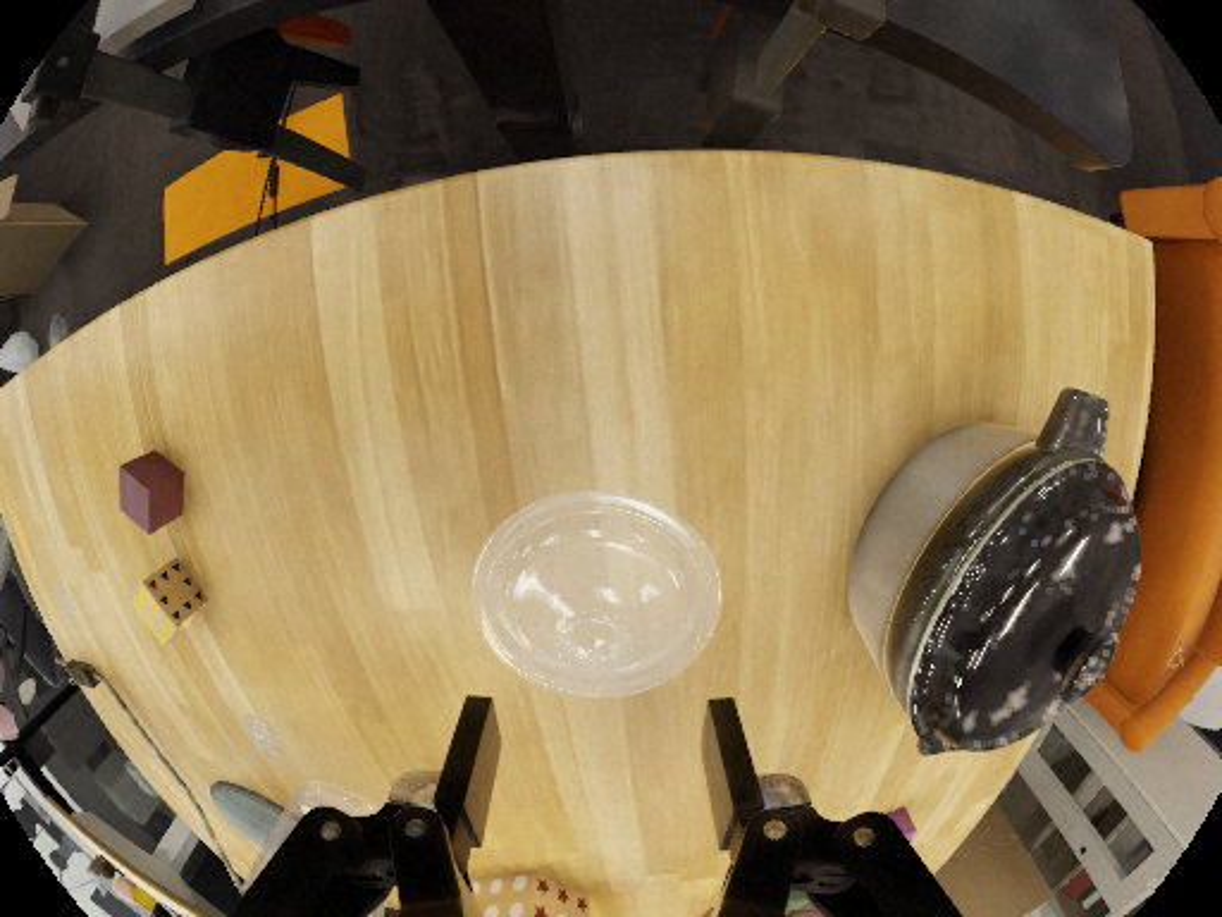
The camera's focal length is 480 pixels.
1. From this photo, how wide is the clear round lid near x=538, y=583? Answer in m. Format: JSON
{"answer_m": 0.092}
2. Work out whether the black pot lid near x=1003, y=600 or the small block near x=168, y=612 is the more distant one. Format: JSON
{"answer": "small block"}
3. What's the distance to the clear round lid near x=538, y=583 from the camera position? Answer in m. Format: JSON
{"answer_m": 0.157}
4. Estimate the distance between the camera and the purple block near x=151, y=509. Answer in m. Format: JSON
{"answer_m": 0.143}
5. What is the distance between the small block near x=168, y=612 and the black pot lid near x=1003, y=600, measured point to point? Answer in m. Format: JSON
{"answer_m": 0.336}
